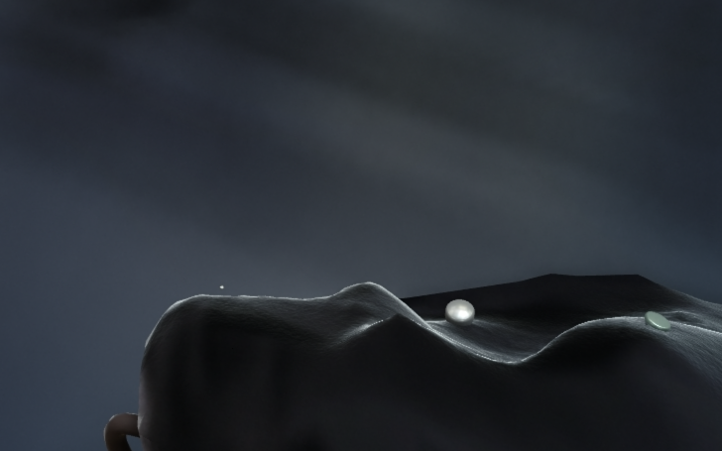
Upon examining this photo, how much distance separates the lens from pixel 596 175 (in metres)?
0.398

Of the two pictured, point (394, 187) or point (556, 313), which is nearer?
point (556, 313)

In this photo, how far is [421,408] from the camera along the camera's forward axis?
18.4 cm

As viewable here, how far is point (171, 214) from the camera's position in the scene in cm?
36.9

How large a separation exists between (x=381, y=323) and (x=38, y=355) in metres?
0.193

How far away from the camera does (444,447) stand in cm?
17.9

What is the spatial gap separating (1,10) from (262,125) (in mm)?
193

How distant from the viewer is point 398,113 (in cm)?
41.8

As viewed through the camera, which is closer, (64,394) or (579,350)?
(579,350)

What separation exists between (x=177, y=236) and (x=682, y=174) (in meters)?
0.277

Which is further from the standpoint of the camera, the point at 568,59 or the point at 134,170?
the point at 568,59

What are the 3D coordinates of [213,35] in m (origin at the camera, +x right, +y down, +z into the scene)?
(-0.092, -0.119, 0.448)

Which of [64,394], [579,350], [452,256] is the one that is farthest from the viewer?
[452,256]

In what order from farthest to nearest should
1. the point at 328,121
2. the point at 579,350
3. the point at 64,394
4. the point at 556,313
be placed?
1. the point at 328,121
2. the point at 556,313
3. the point at 64,394
4. the point at 579,350

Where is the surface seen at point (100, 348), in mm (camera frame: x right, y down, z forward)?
(-117, 55, 325)

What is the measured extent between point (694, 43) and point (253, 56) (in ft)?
0.934

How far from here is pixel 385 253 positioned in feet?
1.187

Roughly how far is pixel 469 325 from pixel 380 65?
7.70 inches

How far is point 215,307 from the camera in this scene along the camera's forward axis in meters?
0.222

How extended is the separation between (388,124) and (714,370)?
24.5 centimetres

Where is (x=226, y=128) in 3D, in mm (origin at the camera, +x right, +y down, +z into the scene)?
(-76, -55, 404)

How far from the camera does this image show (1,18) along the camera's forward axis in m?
0.447

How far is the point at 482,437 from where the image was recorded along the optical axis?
183 millimetres
